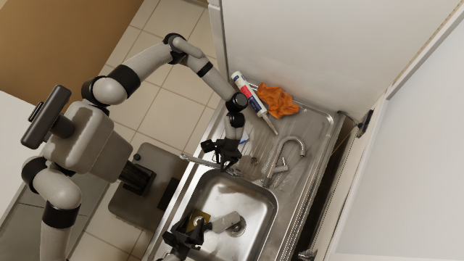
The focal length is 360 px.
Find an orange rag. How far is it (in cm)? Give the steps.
Position in the image: (273, 94)
Edge pixels: (266, 84), (287, 114)
Apparent size = √((287 − 266)² + (114 − 84)²) = 37 px
Actual size ≈ 16.6 cm
Depth = focal length × actual size ÷ apparent size = 360 × 16.6 ÷ 37 = 161.5 cm
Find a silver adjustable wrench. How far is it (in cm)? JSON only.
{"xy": [207, 163], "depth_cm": 128.6}
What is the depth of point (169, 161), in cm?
219.1
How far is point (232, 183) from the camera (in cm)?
156.9
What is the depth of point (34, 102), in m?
2.135
